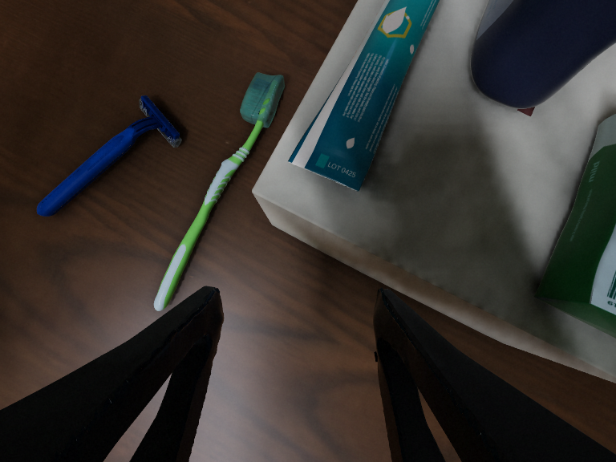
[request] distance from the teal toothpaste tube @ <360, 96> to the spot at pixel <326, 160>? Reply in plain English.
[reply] distance from the teal toothpaste tube @ <360, 96> to the spot at pixel <326, 160> is roughly 2.8 cm
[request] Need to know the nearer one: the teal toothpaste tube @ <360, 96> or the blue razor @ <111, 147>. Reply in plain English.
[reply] In this photo, of the teal toothpaste tube @ <360, 96> and the blue razor @ <111, 147>, the one closer to the camera is the teal toothpaste tube.
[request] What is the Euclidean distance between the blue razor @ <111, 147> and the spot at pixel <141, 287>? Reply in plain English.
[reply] Taking depth into account, the blue razor @ <111, 147> and the spot at pixel <141, 287> are 10.2 cm apart.
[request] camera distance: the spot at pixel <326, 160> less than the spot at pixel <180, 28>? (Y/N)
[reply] Y.
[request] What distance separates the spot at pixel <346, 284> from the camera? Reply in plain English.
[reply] The spot at pixel <346, 284> sits 21.7 cm from the camera.
